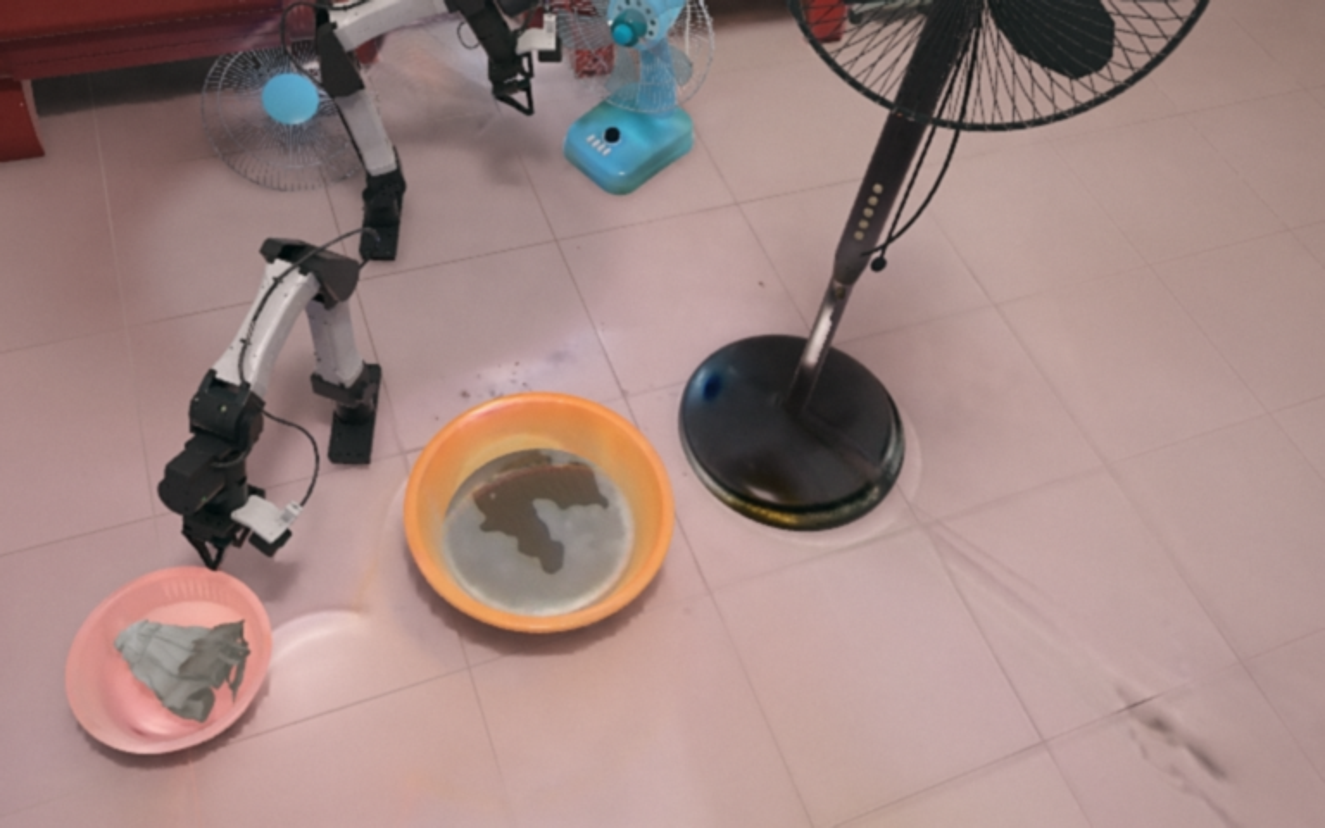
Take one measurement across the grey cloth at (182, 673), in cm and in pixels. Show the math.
True size ≈ 13.0 cm
Edges: (182, 626), (182, 717)
Size in the image = 717 − 626 = 91 px
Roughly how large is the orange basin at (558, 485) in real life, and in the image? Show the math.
True size ≈ 41.5 cm
Edges: (403, 512), (674, 512)
Size in the image = 674 − 403 = 271 px
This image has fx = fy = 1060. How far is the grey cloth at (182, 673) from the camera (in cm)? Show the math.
Depth = focal length × true size ÷ size in the image = 1060 × 13.0 ÷ 91 = 151.4 cm
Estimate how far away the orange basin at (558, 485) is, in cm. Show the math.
Depth = focal length × true size ÷ size in the image = 1060 × 41.5 ÷ 271 = 162.3 cm
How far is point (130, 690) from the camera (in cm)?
152.9
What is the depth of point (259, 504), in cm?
146.3
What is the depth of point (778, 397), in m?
1.884
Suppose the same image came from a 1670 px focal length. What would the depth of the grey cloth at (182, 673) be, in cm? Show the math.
Depth = focal length × true size ÷ size in the image = 1670 × 13.0 ÷ 91 = 238.6 cm
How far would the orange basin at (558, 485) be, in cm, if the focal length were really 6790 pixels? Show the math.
Depth = focal length × true size ÷ size in the image = 6790 × 41.5 ÷ 271 = 1039.8 cm
